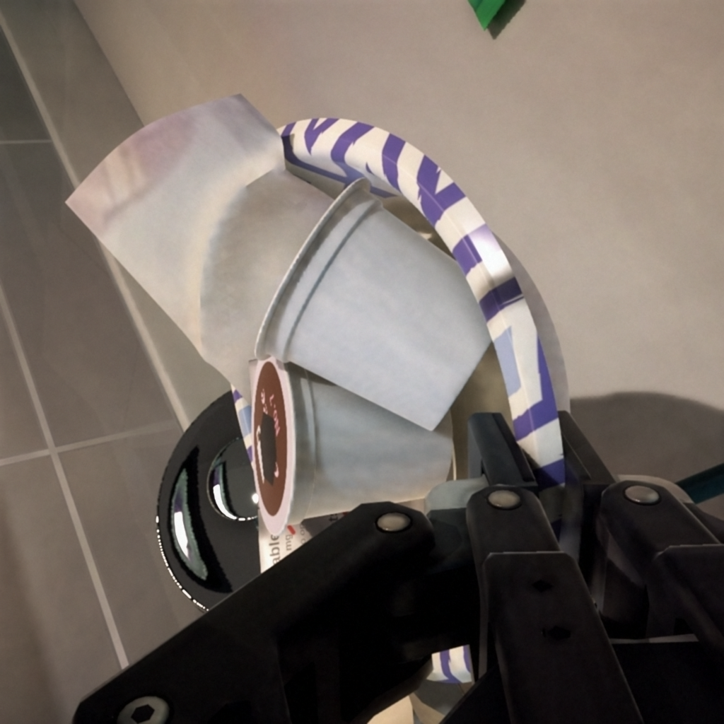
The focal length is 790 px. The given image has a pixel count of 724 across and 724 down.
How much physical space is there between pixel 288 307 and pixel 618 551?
8.4cm

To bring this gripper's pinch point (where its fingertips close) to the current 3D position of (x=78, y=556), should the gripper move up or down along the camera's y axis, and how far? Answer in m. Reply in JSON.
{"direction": "down", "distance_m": 0.117}

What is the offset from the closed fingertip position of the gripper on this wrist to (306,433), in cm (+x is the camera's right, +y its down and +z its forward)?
(-4.6, -0.4, 1.8)

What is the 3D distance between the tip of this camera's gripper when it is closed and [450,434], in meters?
0.037

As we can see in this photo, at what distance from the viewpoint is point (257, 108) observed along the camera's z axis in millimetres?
672

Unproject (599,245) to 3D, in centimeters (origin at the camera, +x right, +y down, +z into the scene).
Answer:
(11.7, -5.7, 39.1)

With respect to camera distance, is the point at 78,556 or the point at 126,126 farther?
the point at 126,126

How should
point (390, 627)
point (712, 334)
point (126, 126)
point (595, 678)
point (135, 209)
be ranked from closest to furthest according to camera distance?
point (595, 678) → point (390, 627) → point (135, 209) → point (712, 334) → point (126, 126)

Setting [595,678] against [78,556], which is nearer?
[595,678]

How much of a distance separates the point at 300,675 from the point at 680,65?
0.322 m

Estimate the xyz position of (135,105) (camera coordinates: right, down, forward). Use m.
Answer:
(-0.266, -0.301, 0.932)

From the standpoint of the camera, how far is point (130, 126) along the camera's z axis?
907mm

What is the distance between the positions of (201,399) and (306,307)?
517mm

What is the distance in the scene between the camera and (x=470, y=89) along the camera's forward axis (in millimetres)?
449

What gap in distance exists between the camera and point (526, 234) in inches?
16.99

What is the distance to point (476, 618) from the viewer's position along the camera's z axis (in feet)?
0.401

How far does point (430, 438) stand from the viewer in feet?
0.668

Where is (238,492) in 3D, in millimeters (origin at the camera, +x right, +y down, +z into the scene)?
(-58, 61, 370)

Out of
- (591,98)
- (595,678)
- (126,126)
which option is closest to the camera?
(595,678)

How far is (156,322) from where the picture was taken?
0.716 meters

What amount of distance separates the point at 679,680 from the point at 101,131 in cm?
90.8

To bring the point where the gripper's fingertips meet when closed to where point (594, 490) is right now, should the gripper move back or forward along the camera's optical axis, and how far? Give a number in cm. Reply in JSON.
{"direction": "back", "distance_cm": 3.8}

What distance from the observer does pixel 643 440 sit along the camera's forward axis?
0.389m

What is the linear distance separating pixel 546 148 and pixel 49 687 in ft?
1.440

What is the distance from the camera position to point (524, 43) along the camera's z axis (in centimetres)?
40.9

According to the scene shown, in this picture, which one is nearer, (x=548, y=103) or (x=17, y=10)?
(x=548, y=103)

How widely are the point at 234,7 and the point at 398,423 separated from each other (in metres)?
0.584
